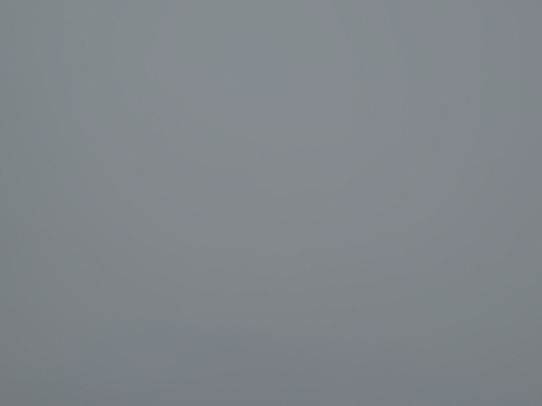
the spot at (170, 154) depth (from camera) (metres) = 1.116
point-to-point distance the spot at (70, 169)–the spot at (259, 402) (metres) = 0.235
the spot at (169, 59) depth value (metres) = 1.054
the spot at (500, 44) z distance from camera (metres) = 1.008
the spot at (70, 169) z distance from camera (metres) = 1.140
